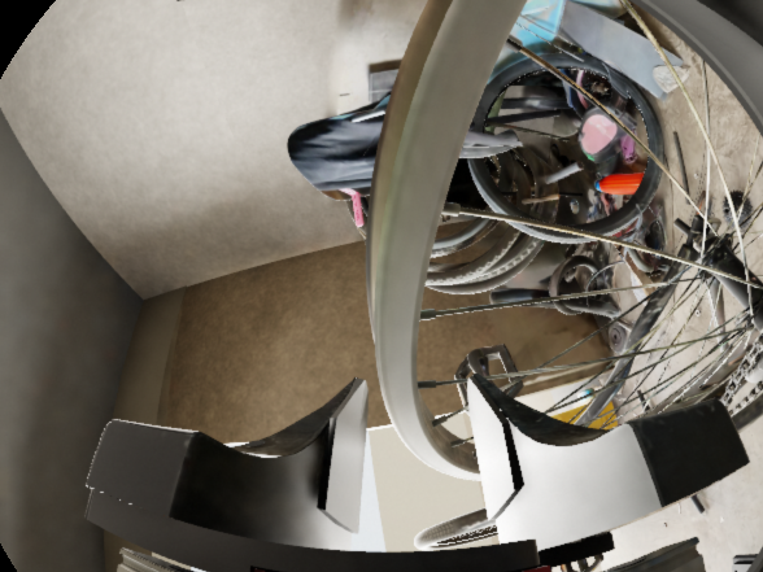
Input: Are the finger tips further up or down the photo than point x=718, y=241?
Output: Down.
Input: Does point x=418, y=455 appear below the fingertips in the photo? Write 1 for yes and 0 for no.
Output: 1.
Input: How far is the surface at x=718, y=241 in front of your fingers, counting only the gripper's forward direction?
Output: 7.2 centimetres.
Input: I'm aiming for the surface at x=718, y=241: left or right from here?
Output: Right.
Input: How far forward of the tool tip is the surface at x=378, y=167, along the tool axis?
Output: 1.7 centimetres.
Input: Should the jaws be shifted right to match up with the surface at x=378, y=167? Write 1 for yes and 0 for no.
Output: 0
